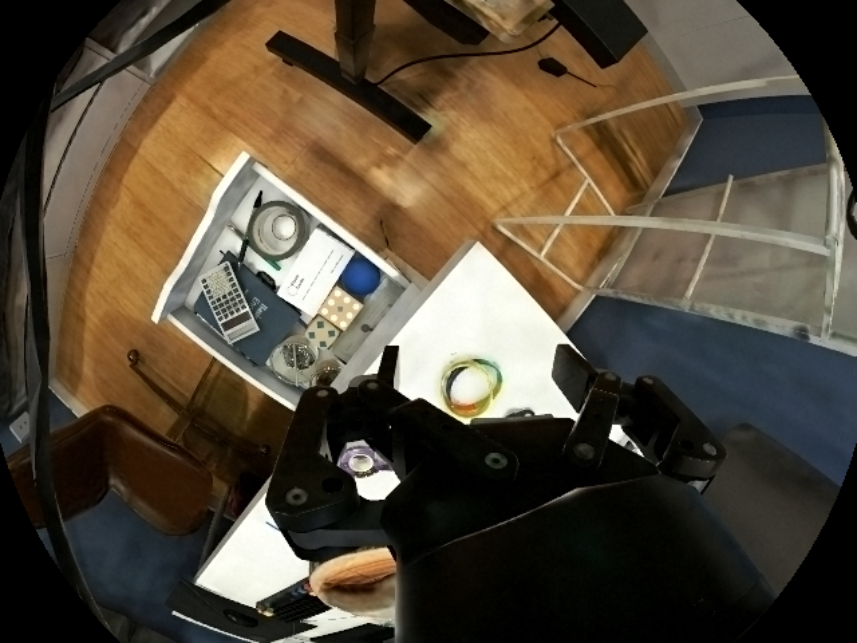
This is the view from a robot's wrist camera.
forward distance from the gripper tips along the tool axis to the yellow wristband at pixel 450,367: 5.3 inches.
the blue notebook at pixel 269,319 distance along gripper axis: 12.4 inches.
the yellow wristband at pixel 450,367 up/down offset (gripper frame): Down 3.3 inches.
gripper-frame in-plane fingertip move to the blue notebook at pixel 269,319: Left 11.7 inches, down 3.6 inches.
